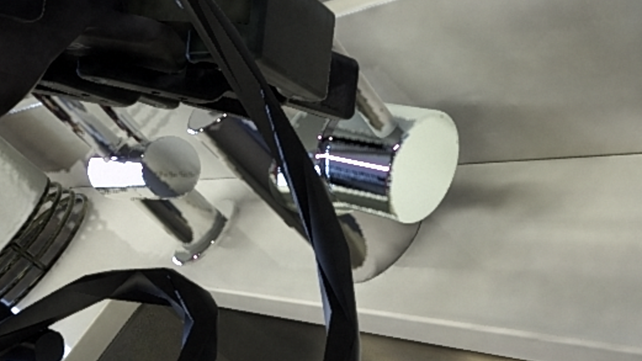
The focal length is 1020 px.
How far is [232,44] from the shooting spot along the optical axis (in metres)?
0.168

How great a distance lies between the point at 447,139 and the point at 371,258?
0.089 meters

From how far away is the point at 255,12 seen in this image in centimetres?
25.8

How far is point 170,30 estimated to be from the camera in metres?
0.273

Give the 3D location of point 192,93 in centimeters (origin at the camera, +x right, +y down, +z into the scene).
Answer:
(-3.7, -2.6, 30.1)

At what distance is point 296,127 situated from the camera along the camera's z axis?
0.449 m

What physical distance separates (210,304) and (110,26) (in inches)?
5.36

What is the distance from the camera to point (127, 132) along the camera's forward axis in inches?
23.69

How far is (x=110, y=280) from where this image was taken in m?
0.160

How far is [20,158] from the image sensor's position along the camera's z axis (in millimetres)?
916

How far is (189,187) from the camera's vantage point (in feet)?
2.013

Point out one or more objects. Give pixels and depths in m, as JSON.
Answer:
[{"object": "chrome faucet", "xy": [195, 238], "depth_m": 0.665}]

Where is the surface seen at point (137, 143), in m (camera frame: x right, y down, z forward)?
(-0.110, -0.022, 0.624)
